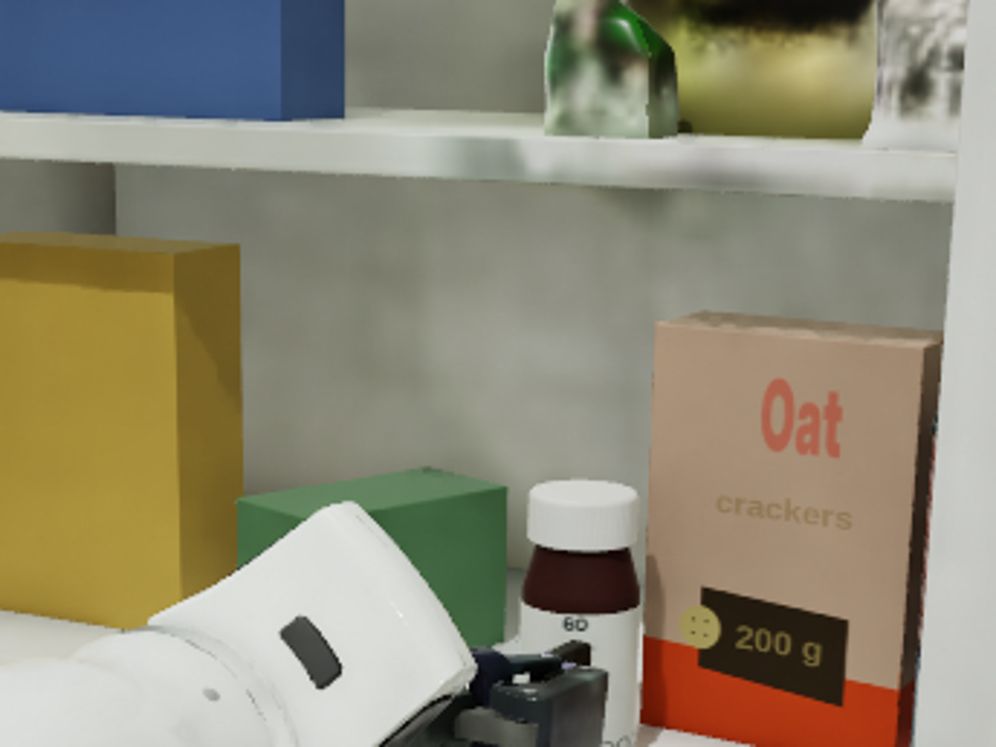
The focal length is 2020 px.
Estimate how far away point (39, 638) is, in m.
1.001
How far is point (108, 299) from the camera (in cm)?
97.4
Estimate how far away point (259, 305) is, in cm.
118.4
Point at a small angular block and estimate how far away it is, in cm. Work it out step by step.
Position in the image: (632, 91)
Opposite edges: (544, 62), (674, 62)
Span in the image = 674 - 544 = 130 px
Physical span ≈ 5.3 cm
Depth = focal length · physical span / span in the image = 2020 · 5.3 / 130 = 82.4 cm
